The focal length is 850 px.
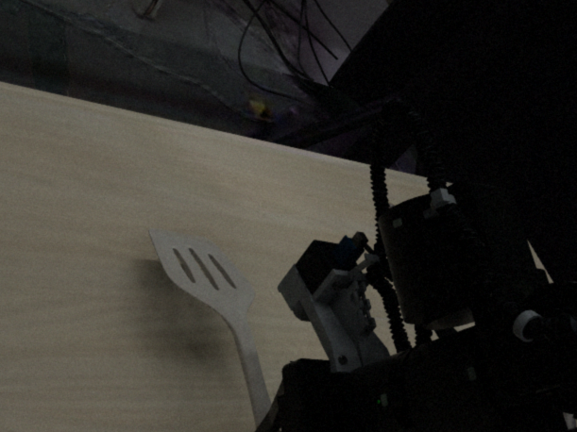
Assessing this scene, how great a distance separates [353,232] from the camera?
910mm

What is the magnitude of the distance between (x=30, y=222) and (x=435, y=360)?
35.5 centimetres

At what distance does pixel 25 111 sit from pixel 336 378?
1.292 ft

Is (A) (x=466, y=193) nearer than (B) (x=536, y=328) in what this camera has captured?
No

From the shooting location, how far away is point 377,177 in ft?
1.731

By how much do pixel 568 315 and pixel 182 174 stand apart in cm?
49.5

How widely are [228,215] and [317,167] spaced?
0.183 m

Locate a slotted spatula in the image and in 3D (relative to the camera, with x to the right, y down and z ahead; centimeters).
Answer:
(236,293), at (-4.0, 5.9, 65.1)

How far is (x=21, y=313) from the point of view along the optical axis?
23.39 inches

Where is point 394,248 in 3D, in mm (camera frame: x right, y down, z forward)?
(57, 17, 464)

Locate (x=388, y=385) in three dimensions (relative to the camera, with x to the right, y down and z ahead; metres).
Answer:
(0.053, 0.090, 0.462)

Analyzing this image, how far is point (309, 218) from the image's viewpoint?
879mm

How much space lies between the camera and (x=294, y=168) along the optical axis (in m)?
0.925

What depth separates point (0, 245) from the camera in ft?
2.040

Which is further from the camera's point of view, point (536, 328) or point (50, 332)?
point (50, 332)

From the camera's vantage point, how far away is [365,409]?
1.542 ft

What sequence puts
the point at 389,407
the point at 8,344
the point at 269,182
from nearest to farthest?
the point at 389,407, the point at 8,344, the point at 269,182

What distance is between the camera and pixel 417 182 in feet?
3.502
